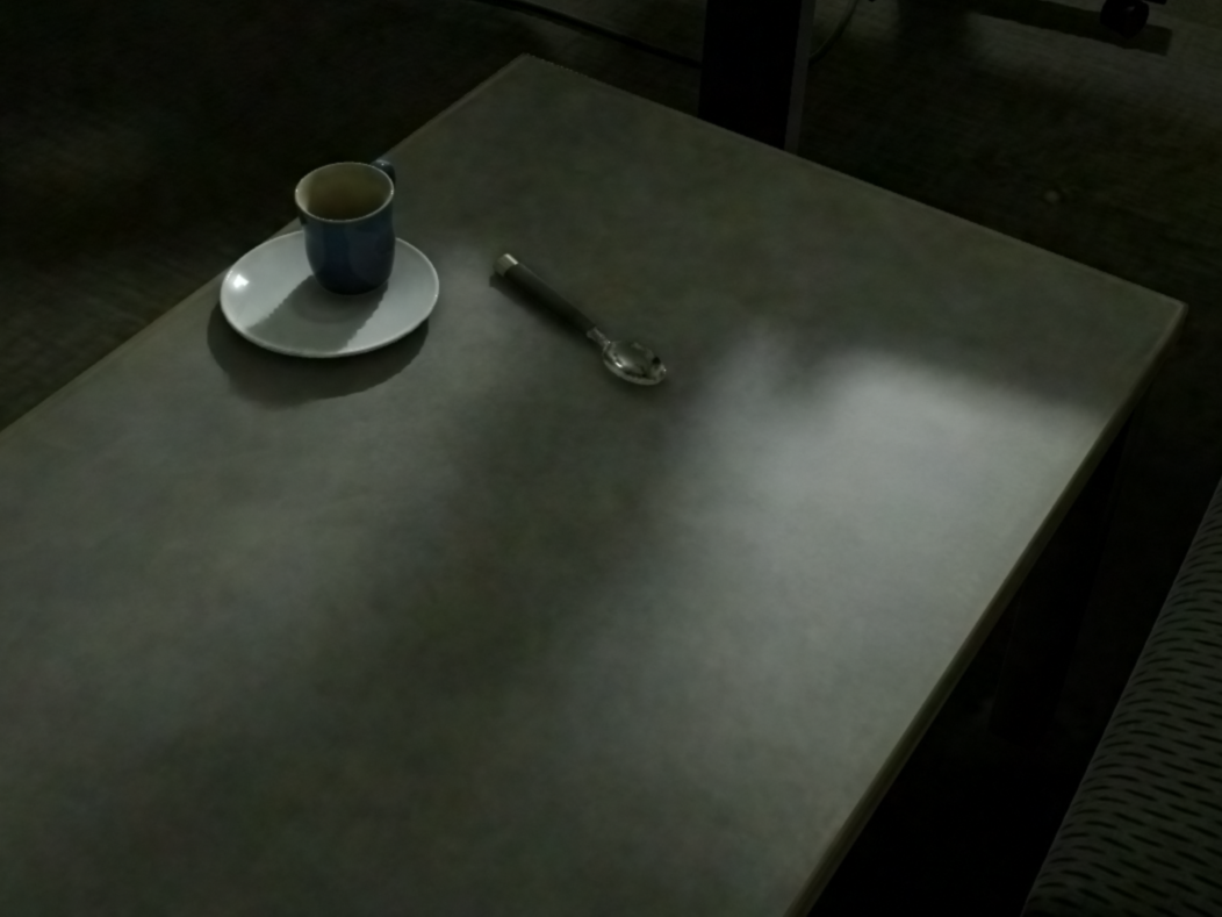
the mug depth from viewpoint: 1.2 m.
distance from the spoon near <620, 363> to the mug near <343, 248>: 0.2 m.
